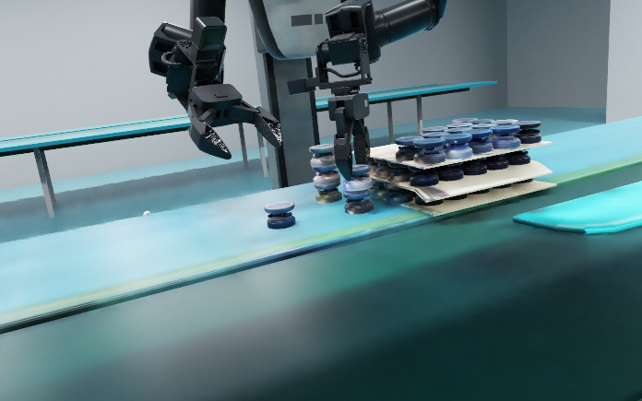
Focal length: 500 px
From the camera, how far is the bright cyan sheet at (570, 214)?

about 873 mm

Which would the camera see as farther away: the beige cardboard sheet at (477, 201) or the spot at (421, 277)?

the beige cardboard sheet at (477, 201)

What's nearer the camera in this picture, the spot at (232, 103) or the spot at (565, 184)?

the spot at (232, 103)

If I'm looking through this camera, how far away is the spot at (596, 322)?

about 557 mm

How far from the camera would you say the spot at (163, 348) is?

about 592 mm

